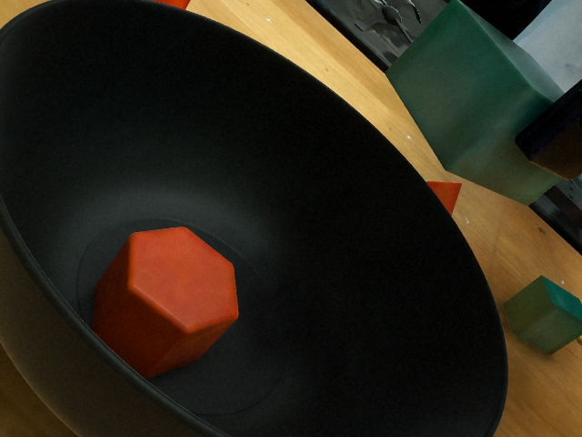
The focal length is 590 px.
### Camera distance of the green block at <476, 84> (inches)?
5.3 inches.

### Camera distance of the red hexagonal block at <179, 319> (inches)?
6.3 inches.

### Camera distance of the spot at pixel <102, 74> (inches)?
7.9 inches.

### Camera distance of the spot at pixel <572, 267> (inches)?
19.3 inches.

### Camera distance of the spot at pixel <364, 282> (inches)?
9.5 inches.

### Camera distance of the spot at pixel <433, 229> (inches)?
9.1 inches.

